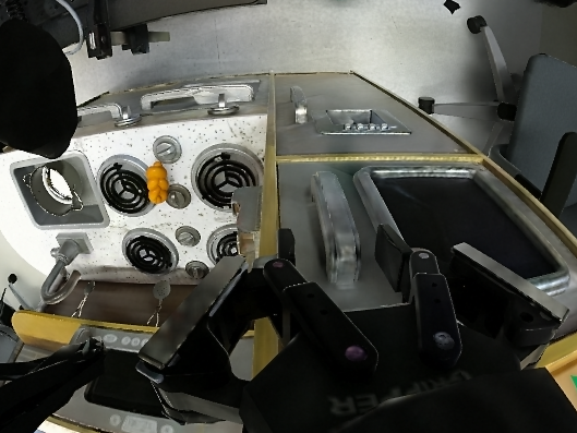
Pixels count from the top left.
### Tell me how far into the scene the silver pot at 61,193 sits, measured from the camera.
[A] 114.2 centimetres
[B] 59.7 centimetres
B

### If I'm looking through this camera, how far away is point 463,16?
[A] 38.5 centimetres
[B] 55.9 centimetres
[C] 117.5 centimetres
[D] 81.0 centimetres
D

### Of the two, the orange toy at 159,181 and point 508,347, which is closest to the camera?
[A] the orange toy at 159,181
[B] point 508,347
B

